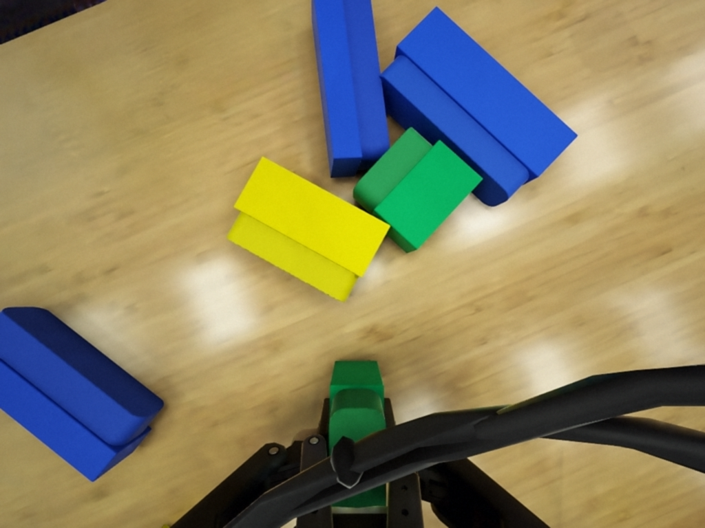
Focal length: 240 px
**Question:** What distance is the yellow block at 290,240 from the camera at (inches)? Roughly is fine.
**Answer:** 6 in.

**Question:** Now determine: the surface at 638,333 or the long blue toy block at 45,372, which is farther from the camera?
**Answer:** The surface at 638,333.

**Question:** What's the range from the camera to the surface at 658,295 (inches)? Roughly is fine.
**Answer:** 7 in.

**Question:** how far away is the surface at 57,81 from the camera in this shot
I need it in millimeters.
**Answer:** 192 mm.

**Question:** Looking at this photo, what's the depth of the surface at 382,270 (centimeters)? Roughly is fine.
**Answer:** 18 cm.

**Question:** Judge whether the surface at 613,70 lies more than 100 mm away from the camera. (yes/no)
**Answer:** Yes.

